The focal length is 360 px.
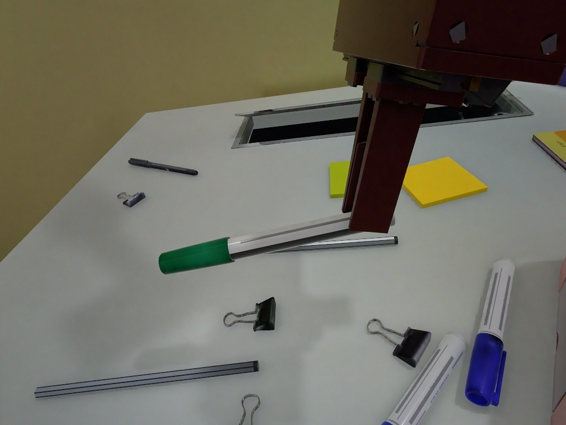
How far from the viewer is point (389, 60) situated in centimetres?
12.7

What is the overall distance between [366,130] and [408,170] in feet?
0.85

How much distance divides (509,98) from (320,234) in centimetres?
51.1

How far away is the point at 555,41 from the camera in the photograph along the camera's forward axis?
0.10m

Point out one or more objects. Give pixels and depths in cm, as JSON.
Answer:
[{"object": "black pen", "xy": [144, 163], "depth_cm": 56.7}, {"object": "grey pencil", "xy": [248, 367], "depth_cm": 26.4}, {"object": "grey cable hatch", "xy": [527, 110], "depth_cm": 51.5}, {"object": "green-capped marker", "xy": [289, 239], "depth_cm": 21.1}, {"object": "blue capped white marker", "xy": [435, 378], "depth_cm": 22.8}]

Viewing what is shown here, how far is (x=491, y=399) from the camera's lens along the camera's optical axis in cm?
21.5

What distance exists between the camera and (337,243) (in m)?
0.35

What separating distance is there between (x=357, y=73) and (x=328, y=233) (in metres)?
0.09

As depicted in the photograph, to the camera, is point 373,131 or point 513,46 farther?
point 373,131

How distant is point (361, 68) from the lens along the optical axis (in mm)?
189

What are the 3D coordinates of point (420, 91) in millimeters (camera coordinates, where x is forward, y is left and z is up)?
(148, -57, 50)

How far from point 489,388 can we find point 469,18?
0.699ft

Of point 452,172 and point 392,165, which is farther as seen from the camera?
point 452,172

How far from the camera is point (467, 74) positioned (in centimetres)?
10.3

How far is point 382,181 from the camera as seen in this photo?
0.19 m

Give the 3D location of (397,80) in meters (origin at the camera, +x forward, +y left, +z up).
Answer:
(0.146, -0.047, 0.053)

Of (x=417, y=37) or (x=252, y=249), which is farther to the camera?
(x=252, y=249)

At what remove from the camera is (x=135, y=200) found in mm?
487
